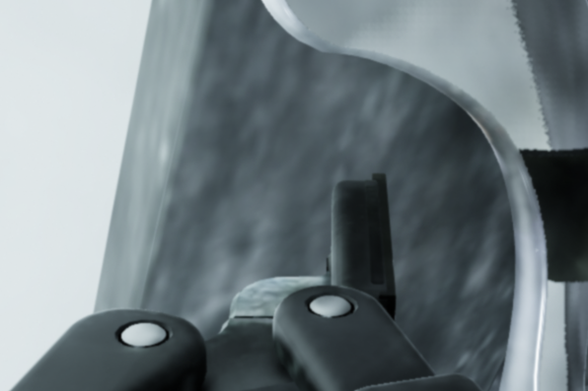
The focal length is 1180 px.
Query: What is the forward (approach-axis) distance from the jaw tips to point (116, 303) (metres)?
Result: Around 0.029 meters
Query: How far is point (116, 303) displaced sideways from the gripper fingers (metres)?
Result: 0.070 meters to the left
